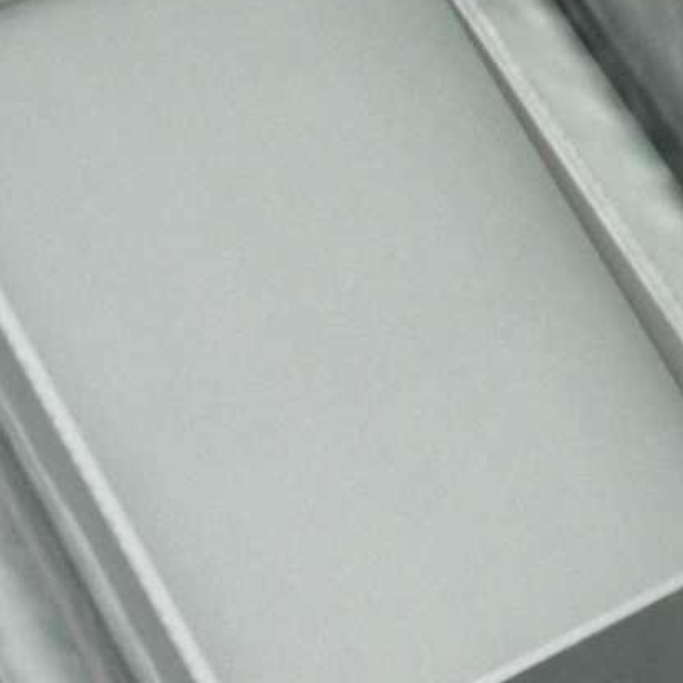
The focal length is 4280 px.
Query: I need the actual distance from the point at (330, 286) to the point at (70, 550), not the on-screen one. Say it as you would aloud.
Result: Nine centimetres.
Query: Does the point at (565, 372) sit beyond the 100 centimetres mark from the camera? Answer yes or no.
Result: No.
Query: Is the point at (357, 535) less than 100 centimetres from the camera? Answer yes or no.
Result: Yes.
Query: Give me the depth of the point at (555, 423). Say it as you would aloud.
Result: Sixty-six centimetres.
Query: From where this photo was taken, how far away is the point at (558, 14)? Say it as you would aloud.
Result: Sixty-two centimetres.
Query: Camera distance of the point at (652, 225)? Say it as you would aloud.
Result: Sixty centimetres.
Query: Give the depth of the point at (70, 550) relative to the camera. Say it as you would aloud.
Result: Sixty-one centimetres.
